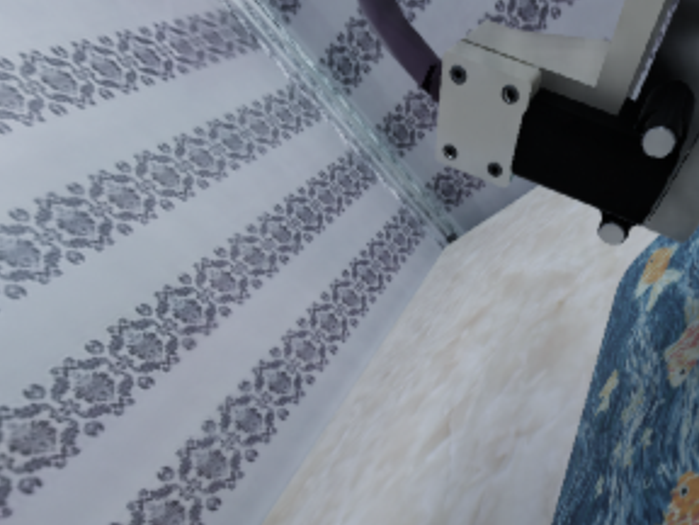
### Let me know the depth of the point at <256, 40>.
86.7 cm or so.

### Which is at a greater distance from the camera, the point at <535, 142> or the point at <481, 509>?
It's the point at <481, 509>.

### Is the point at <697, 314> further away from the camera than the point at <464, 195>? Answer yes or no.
no

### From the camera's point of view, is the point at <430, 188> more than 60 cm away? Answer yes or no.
yes

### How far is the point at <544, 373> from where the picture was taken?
The depth is 28.5 cm.

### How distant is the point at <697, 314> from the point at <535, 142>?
The distance is about 7.6 cm.

